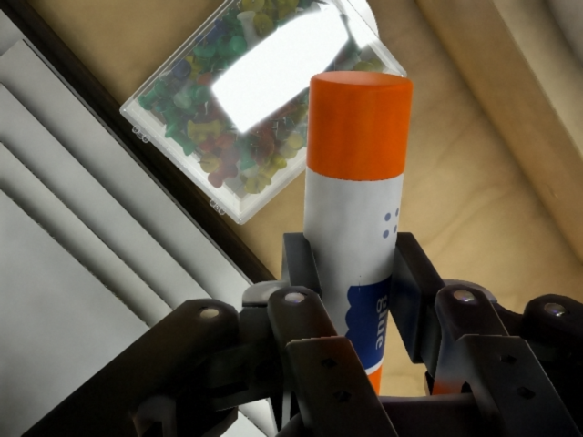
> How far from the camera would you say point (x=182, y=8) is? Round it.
9 inches
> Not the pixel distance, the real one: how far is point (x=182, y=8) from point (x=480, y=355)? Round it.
7 inches
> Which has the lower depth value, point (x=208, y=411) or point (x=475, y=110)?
point (x=208, y=411)
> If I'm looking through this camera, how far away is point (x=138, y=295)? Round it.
10 inches
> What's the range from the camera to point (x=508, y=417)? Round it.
3 inches
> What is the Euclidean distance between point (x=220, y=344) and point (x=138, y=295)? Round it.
6 inches
